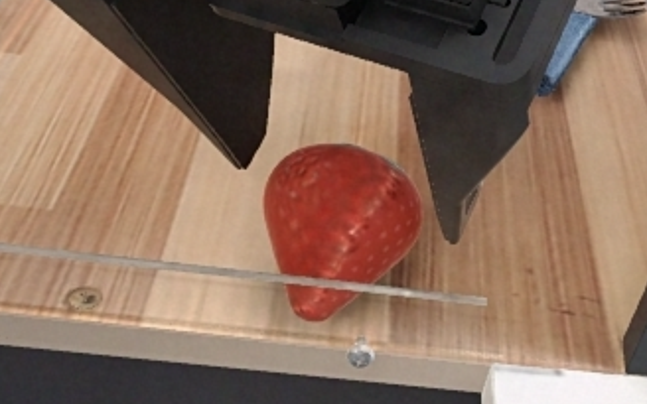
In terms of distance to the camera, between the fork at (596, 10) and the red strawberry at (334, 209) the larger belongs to the fork.
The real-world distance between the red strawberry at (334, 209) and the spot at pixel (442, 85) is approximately 0.084m.
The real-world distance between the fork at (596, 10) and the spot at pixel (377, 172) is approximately 0.189m.
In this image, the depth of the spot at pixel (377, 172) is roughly 0.237m.
